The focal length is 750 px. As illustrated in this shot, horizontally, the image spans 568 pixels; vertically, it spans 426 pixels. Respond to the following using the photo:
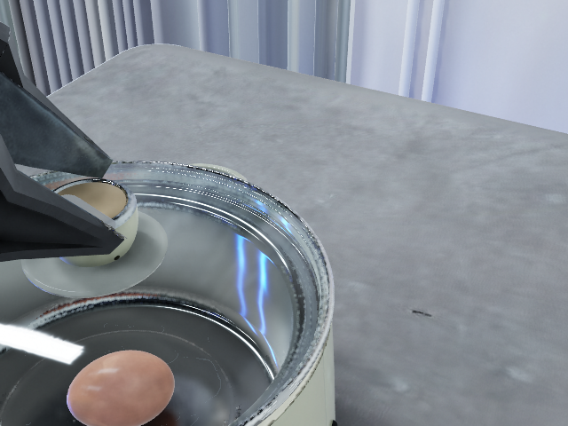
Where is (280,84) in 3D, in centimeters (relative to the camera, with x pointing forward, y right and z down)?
(88.7, -0.4, -15.1)

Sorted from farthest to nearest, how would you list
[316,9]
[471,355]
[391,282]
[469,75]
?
[316,9], [469,75], [391,282], [471,355]

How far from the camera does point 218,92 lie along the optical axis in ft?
2.85

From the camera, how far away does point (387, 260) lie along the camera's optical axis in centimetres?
61.9

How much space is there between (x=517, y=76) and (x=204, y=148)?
0.92 metres

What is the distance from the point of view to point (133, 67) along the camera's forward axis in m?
0.92

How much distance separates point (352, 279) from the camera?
0.60m

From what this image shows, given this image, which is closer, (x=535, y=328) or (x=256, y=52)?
(x=535, y=328)

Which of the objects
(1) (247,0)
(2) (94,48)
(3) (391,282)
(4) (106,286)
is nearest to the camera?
(4) (106,286)

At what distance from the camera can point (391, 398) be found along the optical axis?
19.68 inches

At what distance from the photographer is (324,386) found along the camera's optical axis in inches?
14.38

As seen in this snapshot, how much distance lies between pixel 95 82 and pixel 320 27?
86.1 cm

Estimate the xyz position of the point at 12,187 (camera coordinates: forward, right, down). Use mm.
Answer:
(277, -100, -9)

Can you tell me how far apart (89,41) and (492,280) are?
5.356 ft

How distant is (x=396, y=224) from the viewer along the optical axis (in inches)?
25.97

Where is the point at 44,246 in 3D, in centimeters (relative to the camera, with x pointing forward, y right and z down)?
(30.9, -9.8, 1.4)

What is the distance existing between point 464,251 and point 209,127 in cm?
31.2

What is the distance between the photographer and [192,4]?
188.2 cm

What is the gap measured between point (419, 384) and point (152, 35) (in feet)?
5.17

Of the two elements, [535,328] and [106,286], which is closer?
[106,286]

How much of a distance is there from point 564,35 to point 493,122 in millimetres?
699

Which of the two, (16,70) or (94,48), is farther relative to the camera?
(94,48)

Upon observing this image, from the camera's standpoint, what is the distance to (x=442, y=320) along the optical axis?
561 millimetres
